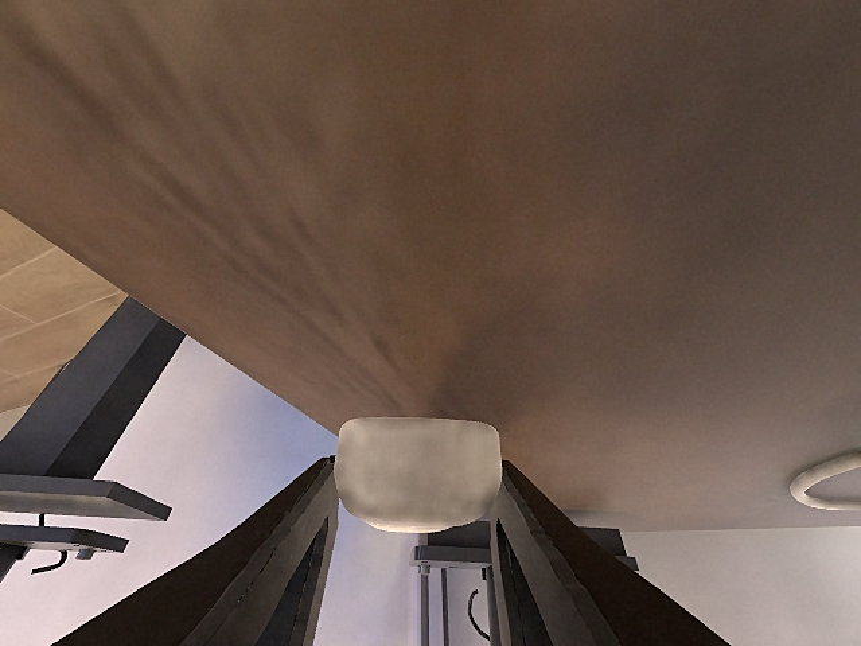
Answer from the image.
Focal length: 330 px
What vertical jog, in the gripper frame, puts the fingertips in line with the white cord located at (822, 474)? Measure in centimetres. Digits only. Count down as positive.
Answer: 9.2
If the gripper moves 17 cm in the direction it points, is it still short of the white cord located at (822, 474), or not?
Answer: no
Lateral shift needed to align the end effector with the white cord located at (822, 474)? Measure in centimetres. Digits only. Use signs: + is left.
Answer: -24.9
